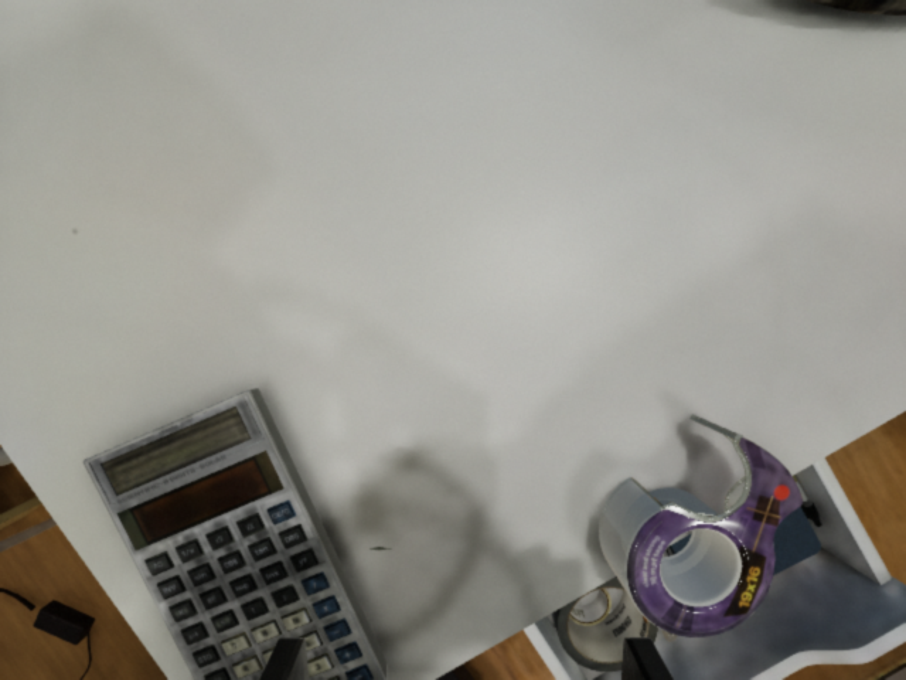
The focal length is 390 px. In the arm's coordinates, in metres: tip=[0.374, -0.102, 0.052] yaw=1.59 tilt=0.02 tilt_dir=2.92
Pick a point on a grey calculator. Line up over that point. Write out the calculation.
Grey calculator: pixel (197, 505)
Spot straight below the gripper: (460, 547)
Offset right in the image ~ -0.101 m
Offset up in the image ~ 0.023 m
Image right, in the arm's axes = (cos(yaw), sin(yaw)) = (cos(1.59), sin(1.59)) = (-0.019, 1.000)
Image up, in the arm's axes = (-sin(yaw), cos(yaw)) = (-1.000, -0.019)
Move = offset right * image right + offset up * image up = -0.101 * (-0.019, 1.000) + 0.023 * (-1.000, -0.019) = (-0.021, -0.101) m
Target = tip + move = (0.374, -0.102) + (-0.021, -0.101) = (0.353, -0.203) m
Length of the move = sqrt((-0.021)**2 + (-0.101)**2) = 0.103 m
Lined up before moving (within 0.02 m)? 0.103 >= 0.02, so no
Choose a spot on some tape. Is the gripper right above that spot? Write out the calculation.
Tape: pixel (729, 564)
Spot straight below the gripper: (460, 547)
Offset right in the image ~ 0.097 m
Offset up in the image ~ 0.005 m, ignoring height (the point only appears below the landing spot because of the viewpoint)
Image right, in the arm's axes = (cos(yaw), sin(yaw)) = (cos(1.59), sin(1.59)) = (-0.019, 1.000)
Image up, in the arm's axes = (-sin(yaw), cos(yaw)) = (-1.000, -0.019)
Move = offset right * image right + offset up * image up = 0.097 * (-0.019, 1.000) + 0.005 * (-1.000, -0.019) = (-0.007, 0.097) m
Target = tip + move = (0.374, -0.102) + (-0.007, 0.097) = (0.367, -0.005) m
Length of the move = sqrt((-0.007)**2 + 0.097**2) = 0.097 m
Lined up (within 0.02 m)? 0.097 >= 0.02, so no
